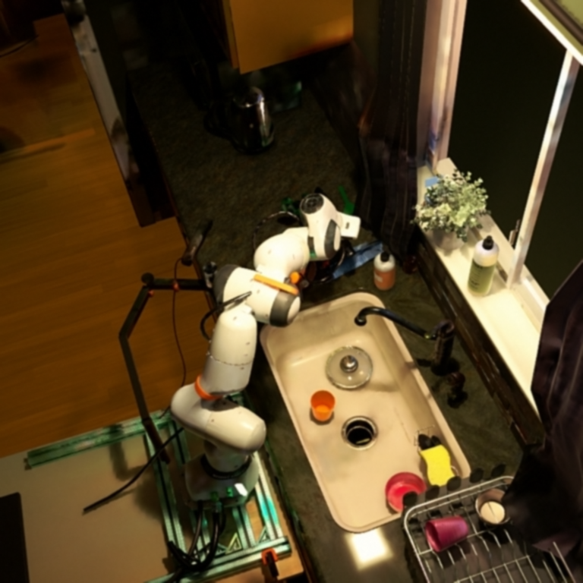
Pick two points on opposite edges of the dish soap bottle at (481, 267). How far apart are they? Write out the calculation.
Physical size ≈ 6.0 cm
Opposite edges: (470, 265), (494, 271)
Size in pixels = √((494 − 470)² + (271 − 265)²) = 25 px
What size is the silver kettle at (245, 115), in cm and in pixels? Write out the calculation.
Physical size ≈ 25.1 cm
Opposite edges: (225, 96), (274, 143)
Size in pixels = √((274 − 225)² + (143 − 96)²) = 68 px
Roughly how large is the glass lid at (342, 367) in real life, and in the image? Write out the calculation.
Physical size ≈ 15.2 cm
Opposite edges: (325, 367), (372, 367)
Size in pixels = 372 − 325 = 47 px
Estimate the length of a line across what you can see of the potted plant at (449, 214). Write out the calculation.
Physical size ≈ 19.7 cm
Opposite edges: (432, 237), (475, 180)
Size in pixels = √((475 − 432)² + (237 − 180)²) = 71 px
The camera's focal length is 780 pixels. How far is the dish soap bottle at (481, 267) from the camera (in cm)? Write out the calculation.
Depth = focal length × physical size ÷ size in pixels = 780 × 6.0 ÷ 25 = 187.2 cm
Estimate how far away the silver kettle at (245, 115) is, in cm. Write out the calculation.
Depth = focal length × physical size ÷ size in pixels = 780 × 25.1 ÷ 68 = 287.9 cm
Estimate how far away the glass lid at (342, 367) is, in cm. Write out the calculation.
Depth = focal length × physical size ÷ size in pixels = 780 × 15.2 ÷ 47 = 252.3 cm
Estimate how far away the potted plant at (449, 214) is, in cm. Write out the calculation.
Depth = focal length × physical size ÷ size in pixels = 780 × 19.7 ÷ 71 = 216.4 cm
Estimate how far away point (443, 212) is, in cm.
205.4
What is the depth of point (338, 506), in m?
2.286
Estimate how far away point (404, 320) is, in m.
2.134
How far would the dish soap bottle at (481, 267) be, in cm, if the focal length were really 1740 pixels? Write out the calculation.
Depth = focal length × physical size ÷ size in pixels = 1740 × 6.0 ÷ 25 = 417.6 cm
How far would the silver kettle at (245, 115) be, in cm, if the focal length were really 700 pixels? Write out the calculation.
Depth = focal length × physical size ÷ size in pixels = 700 × 25.1 ÷ 68 = 258.4 cm
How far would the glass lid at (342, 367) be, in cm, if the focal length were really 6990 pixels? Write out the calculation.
Depth = focal length × physical size ÷ size in pixels = 6990 × 15.2 ÷ 47 = 2260.6 cm
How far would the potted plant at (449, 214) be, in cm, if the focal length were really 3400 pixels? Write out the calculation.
Depth = focal length × physical size ÷ size in pixels = 3400 × 19.7 ÷ 71 = 943.4 cm
